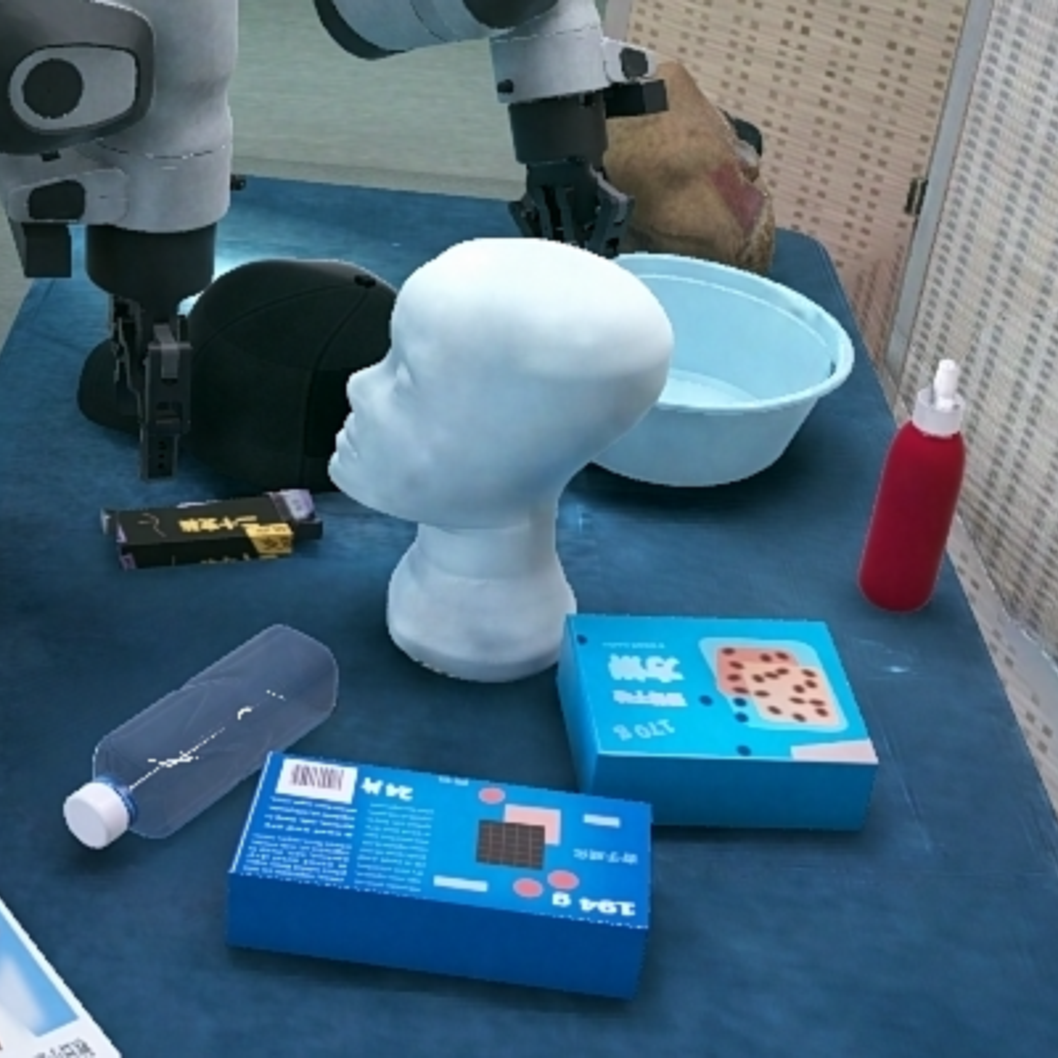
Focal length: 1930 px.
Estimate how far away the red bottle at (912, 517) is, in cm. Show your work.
Real span ≈ 5.3 cm
Endpoints: (873, 507), (949, 527)
Span in the image = √((949 − 873)² + (527 − 507)²) = 79 px
Depth = focal length × real span / span in the image = 1930 × 5.3 / 79 = 129.5 cm
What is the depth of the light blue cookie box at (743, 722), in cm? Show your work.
Real span ≈ 17.8 cm
Endpoints: (563, 717), (864, 726)
Span in the image = √((864 − 563)² + (726 − 717)²) = 301 px
Depth = focal length × real span / span in the image = 1930 × 17.8 / 301 = 114.1 cm
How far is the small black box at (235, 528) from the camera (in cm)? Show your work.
Real span ≈ 13.3 cm
Endpoints: (119, 540), (322, 520)
Span in the image = √((322 − 119)² + (540 − 520)²) = 204 px
Depth = focal length × real span / span in the image = 1930 × 13.3 / 204 = 125.8 cm
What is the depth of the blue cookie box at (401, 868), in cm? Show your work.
Real span ≈ 21.1 cm
Endpoints: (235, 846), (647, 902)
Span in the image = √((647 − 235)² + (902 − 846)²) = 416 px
Depth = focal length × real span / span in the image = 1930 × 21.1 / 416 = 97.9 cm
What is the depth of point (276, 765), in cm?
103.6
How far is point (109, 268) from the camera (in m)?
1.12
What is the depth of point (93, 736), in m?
1.11
